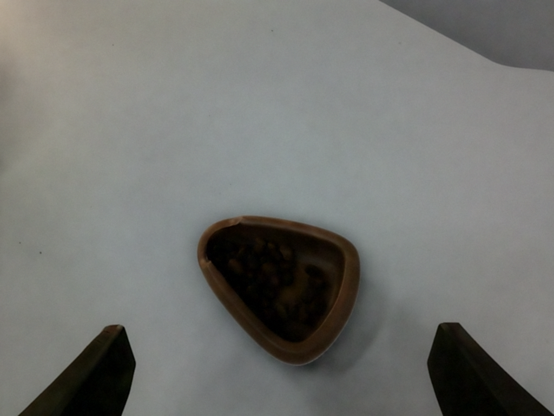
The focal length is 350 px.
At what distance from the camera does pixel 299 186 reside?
0.246 meters

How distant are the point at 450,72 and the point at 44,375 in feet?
1.199

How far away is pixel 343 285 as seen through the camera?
18.4 cm

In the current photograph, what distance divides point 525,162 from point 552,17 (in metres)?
0.132

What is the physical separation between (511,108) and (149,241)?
298mm

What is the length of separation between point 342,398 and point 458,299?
0.298ft

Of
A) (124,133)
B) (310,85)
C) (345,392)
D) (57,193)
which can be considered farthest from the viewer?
(310,85)

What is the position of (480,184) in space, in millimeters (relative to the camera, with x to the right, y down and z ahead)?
(145, -16, 246)

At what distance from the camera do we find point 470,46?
1.130 feet

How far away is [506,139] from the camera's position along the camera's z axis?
26.6 cm

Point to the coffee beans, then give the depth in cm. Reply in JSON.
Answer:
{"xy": [315, 283], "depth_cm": 20.4}

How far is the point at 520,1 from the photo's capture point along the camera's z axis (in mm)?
292

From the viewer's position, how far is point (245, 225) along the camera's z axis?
7.98 inches

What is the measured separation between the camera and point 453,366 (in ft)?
0.332

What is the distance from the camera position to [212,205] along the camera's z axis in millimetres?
239

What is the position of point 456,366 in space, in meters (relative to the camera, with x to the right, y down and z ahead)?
(0.052, 0.046, 0.100)

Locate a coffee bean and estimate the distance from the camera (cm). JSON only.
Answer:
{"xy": [316, 305], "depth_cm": 19.6}

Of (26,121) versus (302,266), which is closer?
(302,266)

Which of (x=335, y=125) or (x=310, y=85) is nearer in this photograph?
(x=335, y=125)
